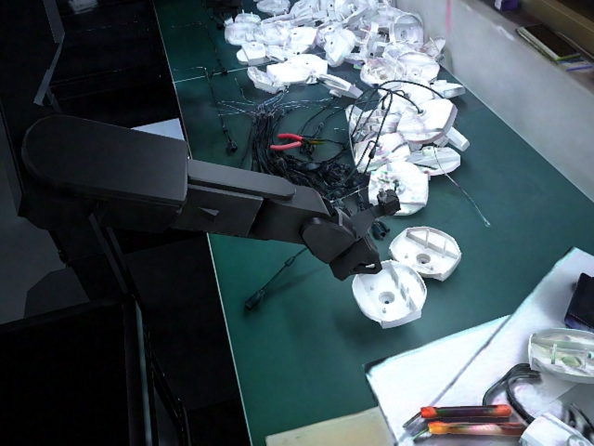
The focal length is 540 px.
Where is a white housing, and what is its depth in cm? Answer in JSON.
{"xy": [263, 85], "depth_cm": 136.0}
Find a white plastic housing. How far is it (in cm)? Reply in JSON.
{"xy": [370, 291], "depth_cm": 83.2}
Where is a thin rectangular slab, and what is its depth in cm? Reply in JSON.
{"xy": [567, 52], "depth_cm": 102.7}
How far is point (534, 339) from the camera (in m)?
0.78
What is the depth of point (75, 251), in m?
1.19
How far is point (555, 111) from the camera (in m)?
1.06
